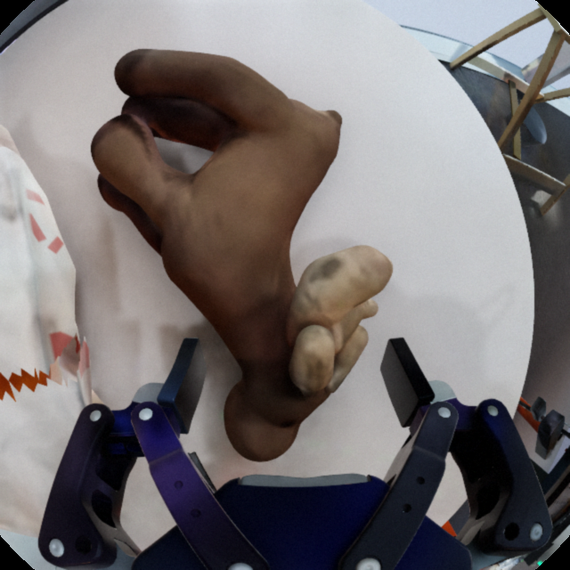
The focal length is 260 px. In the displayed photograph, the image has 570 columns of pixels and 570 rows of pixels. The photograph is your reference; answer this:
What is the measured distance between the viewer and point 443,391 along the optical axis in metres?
0.081

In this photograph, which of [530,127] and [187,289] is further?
[530,127]

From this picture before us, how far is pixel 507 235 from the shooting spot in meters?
0.143

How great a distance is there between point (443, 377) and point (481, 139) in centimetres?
17.8

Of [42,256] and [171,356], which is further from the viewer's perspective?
[171,356]

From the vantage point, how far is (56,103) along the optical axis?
0.123 meters

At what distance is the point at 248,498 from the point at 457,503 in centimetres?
30.1

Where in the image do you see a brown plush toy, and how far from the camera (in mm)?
(245, 260), 88 mm

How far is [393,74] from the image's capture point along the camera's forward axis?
0.425 ft

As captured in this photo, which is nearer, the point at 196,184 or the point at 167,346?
the point at 196,184

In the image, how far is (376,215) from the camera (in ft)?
0.459

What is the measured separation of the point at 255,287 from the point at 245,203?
1.16 inches

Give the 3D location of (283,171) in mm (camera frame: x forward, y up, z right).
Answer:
(89, 41, 0)

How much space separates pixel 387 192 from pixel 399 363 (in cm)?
9.7

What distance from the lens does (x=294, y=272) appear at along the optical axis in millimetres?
142

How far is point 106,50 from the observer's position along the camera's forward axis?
119mm

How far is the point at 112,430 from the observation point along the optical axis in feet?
0.211

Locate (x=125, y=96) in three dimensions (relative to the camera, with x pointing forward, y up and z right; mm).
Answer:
(127, 134, -114)
